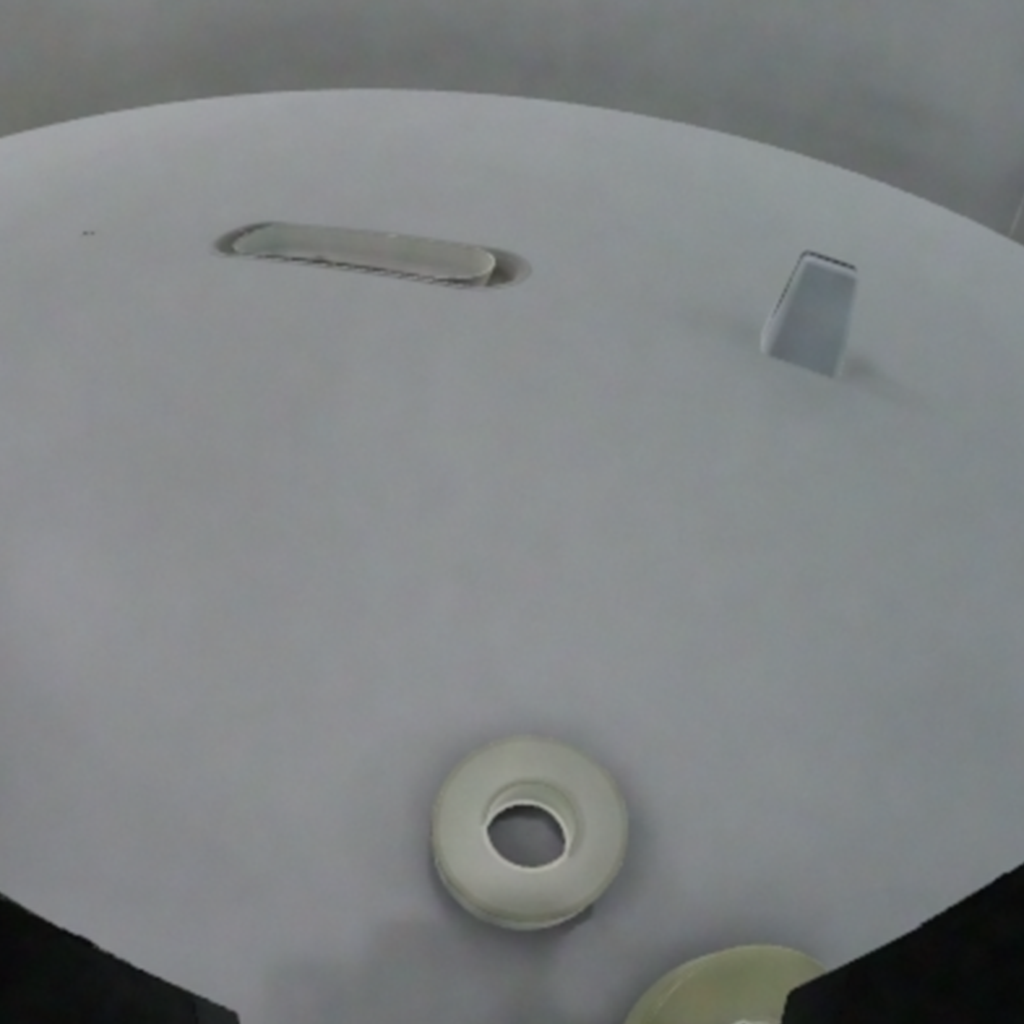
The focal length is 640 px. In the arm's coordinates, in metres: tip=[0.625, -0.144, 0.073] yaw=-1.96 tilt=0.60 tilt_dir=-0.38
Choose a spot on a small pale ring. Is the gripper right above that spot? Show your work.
Small pale ring: pixel (491, 777)
Going straight down, the gripper lands at: (496, 1009)
Gap right in the picture ≈ -0.001 m
Gap up in the picture ≈ 0.056 m
Picture right, in the arm's axes = (cos(yaw), sin(yaw)) = (cos(-1.96), sin(-1.96)) = (-0.379, -0.925)
Picture up, in the arm's axes = (-sin(yaw), cos(yaw)) = (0.925, -0.379)
Move = gap right * picture right + gap up * picture up = -0.001 * (-0.379, -0.925) + 0.056 * (0.925, -0.379) = (0.052, -0.020) m
Goal = tip + move = (0.625, -0.144) + (0.052, -0.020) = (0.677, -0.164) m
Length of the move = sqrt(0.052^2 + (-0.020)^2) = 0.056 m
Lined up (within 0.02 m)? 0.056 >= 0.02, so no
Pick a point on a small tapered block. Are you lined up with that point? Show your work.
Small tapered block: pixel (814, 308)
Going straight down, the gripper lands at: (496, 1009)
Gap right in the picture ≈ 0.172 m
Gap up in the picture ≈ 0.276 m
Picture right, in the arm's axes = (cos(yaw), sin(yaw)) = (cos(-1.96), sin(-1.96)) = (-0.379, -0.925)
Picture up, in the arm's axes = (-sin(yaw), cos(yaw)) = (0.925, -0.379)
Move = gap right * picture right + gap up * picture up = 0.172 * (-0.379, -0.925) + 0.276 * (0.925, -0.379) = (0.190, -0.264) m
Goal = tip + move = (0.625, -0.144) + (0.190, -0.264) = (0.815, -0.408) m
Length of the move = sqrt(0.190^2 + (-0.264)^2) = 0.325 m
Lined up (within 0.02 m)? 0.325 >= 0.02, so no
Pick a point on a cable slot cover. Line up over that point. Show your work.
Cable slot cover: pixel (454, 269)
Going straight down, the gripper lands at: (496, 1009)
Gap right in the picture ≈ -0.011 m
Gap up in the picture ≈ 0.394 m
Picture right, in the arm's axes = (cos(yaw), sin(yaw)) = (cos(-1.96), sin(-1.96)) = (-0.379, -0.925)
Picture up, in the arm's axes = (-sin(yaw), cos(yaw)) = (0.925, -0.379)
Move = gap right * picture right + gap up * picture up = -0.011 * (-0.379, -0.925) + 0.394 * (0.925, -0.379) = (0.369, -0.139) m
Goal = tip + move = (0.625, -0.144) + (0.369, -0.139) = (0.994, -0.283) m
Length of the move = sqrt(0.369^2 + (-0.139)^2) = 0.394 m
Already lined up (within 0.02 m)? 0.394 >= 0.02, so no
